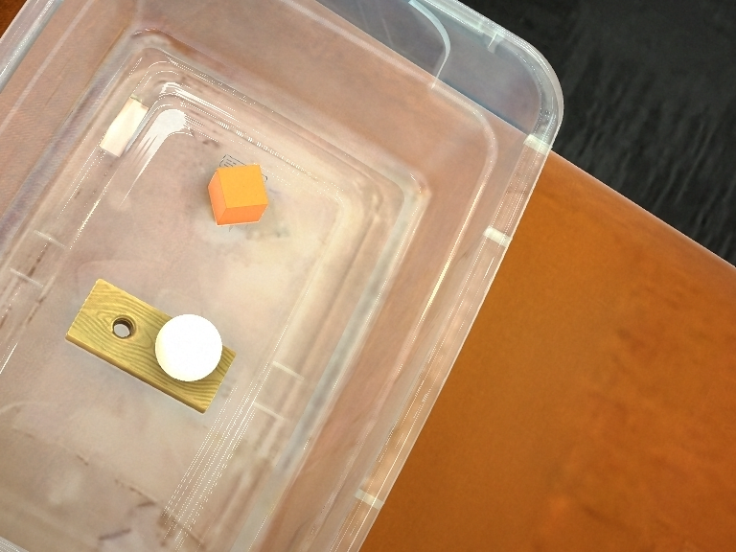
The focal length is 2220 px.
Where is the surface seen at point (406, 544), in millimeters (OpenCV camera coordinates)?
(21, 149, 1226)

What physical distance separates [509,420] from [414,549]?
0.331ft

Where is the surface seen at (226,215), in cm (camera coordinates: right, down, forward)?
(-8.0, -3.4, 125.2)

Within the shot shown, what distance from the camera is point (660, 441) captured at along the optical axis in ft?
4.261

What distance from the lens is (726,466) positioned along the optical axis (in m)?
1.306

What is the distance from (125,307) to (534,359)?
24.6 centimetres

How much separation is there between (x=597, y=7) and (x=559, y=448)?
31.84 inches

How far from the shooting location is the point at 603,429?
50.80 inches

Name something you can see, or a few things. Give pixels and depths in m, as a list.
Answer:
- orange cube [247, 186]: 1.252 m
- white ball [195, 335]: 1.184 m

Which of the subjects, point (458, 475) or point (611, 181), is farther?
point (611, 181)

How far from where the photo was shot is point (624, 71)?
1980mm

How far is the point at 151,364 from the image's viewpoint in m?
1.208

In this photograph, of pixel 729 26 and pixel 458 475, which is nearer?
pixel 458 475

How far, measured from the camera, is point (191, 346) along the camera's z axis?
3.878 feet

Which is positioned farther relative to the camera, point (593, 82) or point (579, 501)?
point (593, 82)

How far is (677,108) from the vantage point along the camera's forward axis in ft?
6.496

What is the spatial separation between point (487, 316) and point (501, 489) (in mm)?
107

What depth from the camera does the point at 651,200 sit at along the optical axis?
192.8 centimetres
